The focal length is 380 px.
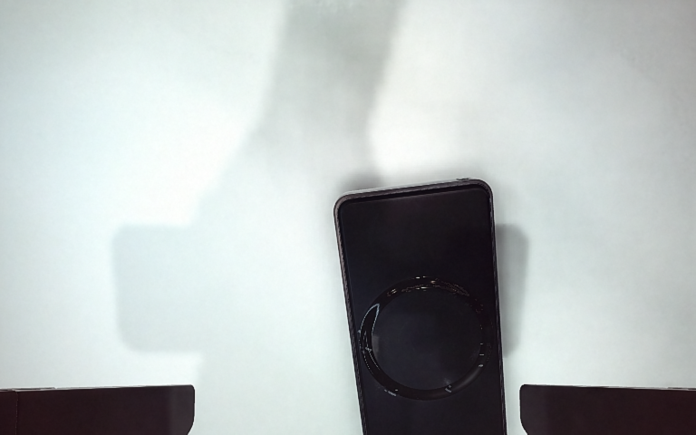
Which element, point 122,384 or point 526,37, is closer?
point 526,37

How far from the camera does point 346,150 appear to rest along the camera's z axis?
0.590ft

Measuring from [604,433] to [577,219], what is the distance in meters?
0.133

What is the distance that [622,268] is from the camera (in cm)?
18.6

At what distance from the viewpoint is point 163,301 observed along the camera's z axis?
0.196 m

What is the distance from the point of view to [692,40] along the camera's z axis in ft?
0.549

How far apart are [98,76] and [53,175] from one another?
54 millimetres

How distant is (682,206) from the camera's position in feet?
0.592

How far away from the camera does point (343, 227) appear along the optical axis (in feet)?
0.549

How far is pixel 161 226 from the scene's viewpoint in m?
0.189

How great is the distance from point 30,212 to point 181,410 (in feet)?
0.521

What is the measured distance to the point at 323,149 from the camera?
0.180 m

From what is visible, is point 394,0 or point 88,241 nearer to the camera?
point 394,0

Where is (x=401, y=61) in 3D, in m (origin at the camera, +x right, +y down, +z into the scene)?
(0.024, -0.071, 0.172)

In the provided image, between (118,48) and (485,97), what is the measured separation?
16.9cm

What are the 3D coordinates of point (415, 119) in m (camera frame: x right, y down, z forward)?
(0.031, -0.046, 0.176)

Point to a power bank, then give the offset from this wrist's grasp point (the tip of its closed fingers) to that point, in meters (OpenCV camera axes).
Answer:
[412,275], offset (0.027, -0.023, 0.068)
